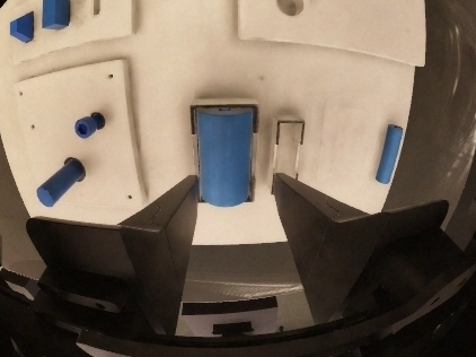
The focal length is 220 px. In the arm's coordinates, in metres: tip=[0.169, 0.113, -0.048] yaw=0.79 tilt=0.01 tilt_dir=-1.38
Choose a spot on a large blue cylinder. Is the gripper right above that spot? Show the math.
Large blue cylinder: pixel (230, 188)
Where the gripper would land: (234, 169)
Gap right in the picture ≈ -0.001 m
Gap up in the picture ≈ -0.013 m
Picture right, in the arm's axes = (cos(yaw), sin(yaw)) = (cos(0.79), sin(0.79)) = (0.704, 0.710)
Picture up, in the arm's axes = (-sin(yaw), cos(yaw)) = (-0.710, 0.704)
Move = gap right × picture right + gap up × picture up = -0.001 × (0.704, 0.710) + (-0.013) × (-0.710, 0.704) = (0.009, -0.010) m
Target = tip + move = (0.169, 0.113) + (0.009, -0.010) = (0.178, 0.103) m
Length of the move = √(0.009² + (-0.010)²) = 0.013 m
Lined up (within 0.02 m)? 0.013 < 0.02, so yes
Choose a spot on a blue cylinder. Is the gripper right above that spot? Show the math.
Blue cylinder: pixel (59, 186)
Where the gripper would land: (234, 169)
Gap right in the picture ≈ -0.116 m
Gap up in the picture ≈ -0.009 m
Picture right, in the arm's axes = (cos(yaw), sin(yaw)) = (cos(0.79), sin(0.79)) = (0.704, 0.710)
Picture up, in the arm's axes = (-sin(yaw), cos(yaw)) = (-0.710, 0.704)
Move = gap right × picture right + gap up × picture up = -0.116 × (0.704, 0.710) + (-0.009) × (-0.710, 0.704) = (-0.075, -0.089) m
Target = tip + move = (0.169, 0.113) + (-0.075, -0.089) = (0.094, 0.024) m
Length of the move = √((-0.075)² + (-0.089)²) = 0.116 m
Lined up (within 0.02 m)? 0.116 ≥ 0.02, so no
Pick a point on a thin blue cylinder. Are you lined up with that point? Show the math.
Thin blue cylinder: pixel (388, 145)
Where the gripper would land: (234, 169)
Gap right in the picture ≈ 0.128 m
Gap up in the picture ≈ 0.004 m
Picture right, in the arm's axes = (cos(yaw), sin(yaw)) = (cos(0.79), sin(0.79)) = (0.704, 0.710)
Picture up, in the arm's axes = (-sin(yaw), cos(yaw)) = (-0.710, 0.704)
Move = gap right × picture right + gap up × picture up = 0.128 × (0.704, 0.710) + 0.004 × (-0.710, 0.704) = (0.087, 0.094) m
Target = tip + move = (0.169, 0.113) + (0.087, 0.094) = (0.256, 0.207) m
Length of the move = √(0.087² + 0.094²) = 0.128 m
Lined up (within 0.02 m)? 0.128 ≥ 0.02, so no
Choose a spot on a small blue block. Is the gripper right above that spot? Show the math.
Small blue block: pixel (23, 26)
Where the gripper would land: (234, 169)
Gap right in the picture ≈ -0.147 m
Gap up in the picture ≈ 0.105 m
Picture right, in the arm's axes = (cos(yaw), sin(yaw)) = (cos(0.79), sin(0.79)) = (0.704, 0.710)
Picture up, in the arm's axes = (-sin(yaw), cos(yaw)) = (-0.710, 0.704)
Move = gap right × picture right + gap up × picture up = -0.147 × (0.704, 0.710) + 0.105 × (-0.710, 0.704) = (-0.178, -0.030) m
Target = tip + move = (0.169, 0.113) + (-0.178, -0.030) = (-0.009, 0.083) m
Length of the move = √((-0.178)² + (-0.030)²) = 0.181 m
Lined up (within 0.02 m)? 0.181 ≥ 0.02, so no
